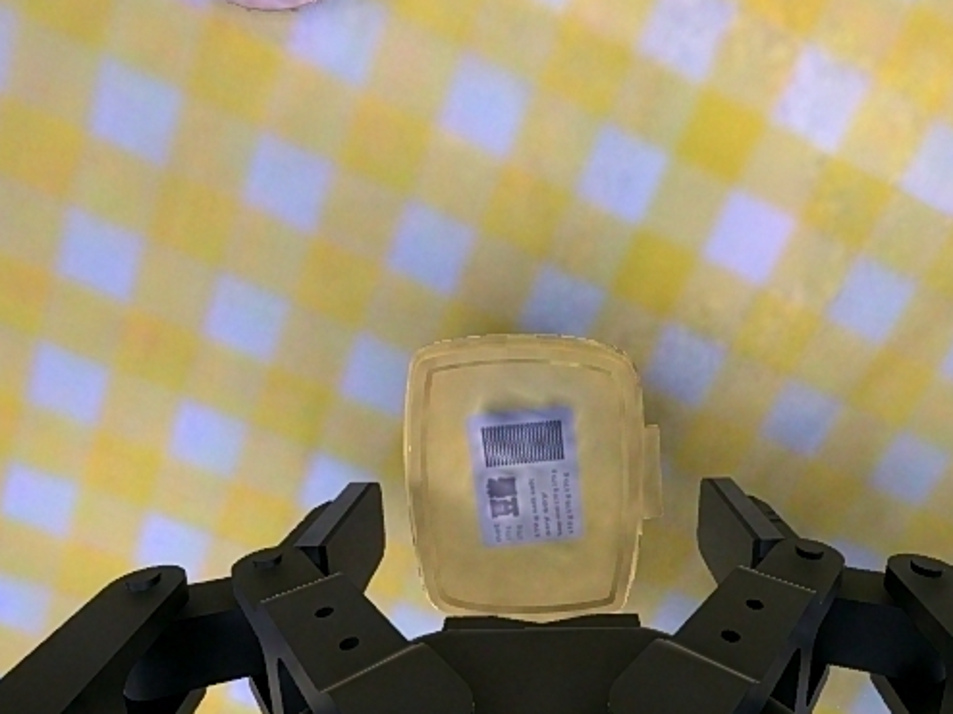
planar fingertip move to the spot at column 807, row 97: right 0.096 m / up 0.124 m
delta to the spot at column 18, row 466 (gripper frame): left 0.213 m / down 0.014 m / forward 0.072 m
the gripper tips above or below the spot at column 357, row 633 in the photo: above
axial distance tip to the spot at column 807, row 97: 0.072 m
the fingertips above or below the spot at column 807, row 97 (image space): below
